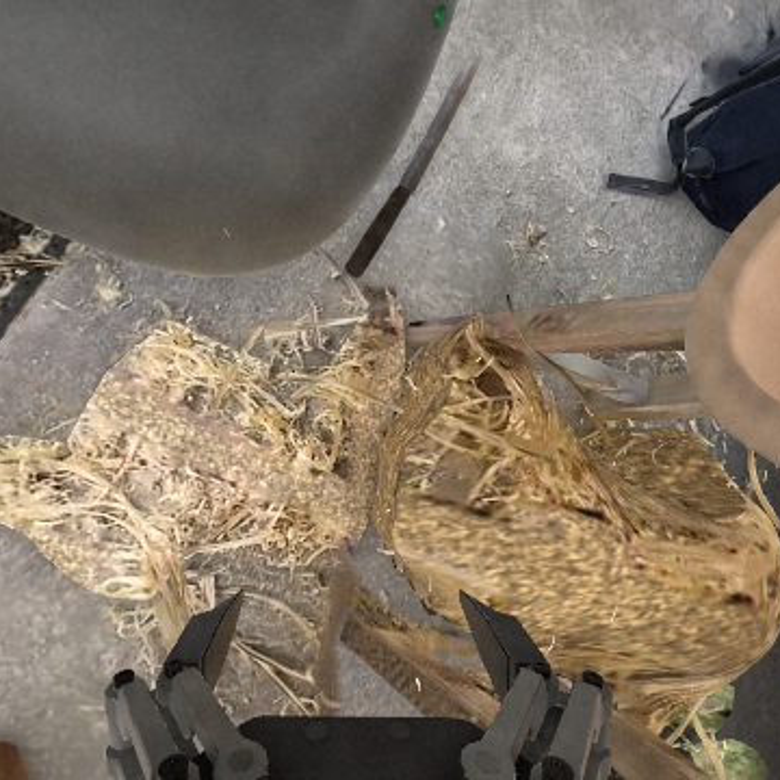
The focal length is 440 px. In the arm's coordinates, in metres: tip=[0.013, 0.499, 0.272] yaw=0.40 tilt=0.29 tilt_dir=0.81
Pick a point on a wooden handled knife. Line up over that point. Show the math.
Wooden handled knife: pixel (362, 248)
Where the gripper would land: (271, 486)
Offset right in the image ≈ 0.111 m
Offset up in the image ≈ 0.292 m
Image right, in the arm's axes = (cos(yaw), sin(yaw)) = (cos(0.40), sin(0.40)) = (0.921, 0.389)
Image up, in the arm's axes = (-sin(yaw), cos(yaw)) = (-0.389, 0.921)
Move = offset right × image right + offset up × image up = 0.111 × (0.921, 0.389) + 0.292 × (-0.389, 0.921) = (-0.011, 0.312) m
New position = tip + move = (0.013, 0.499) + (-0.011, 0.312) = (0.002, 0.811) m
Distance to move = √((-0.011)² + 0.312²) = 0.312 m
Lined up to begin with (within 0.02 m)? 0.312 ≥ 0.02, so no
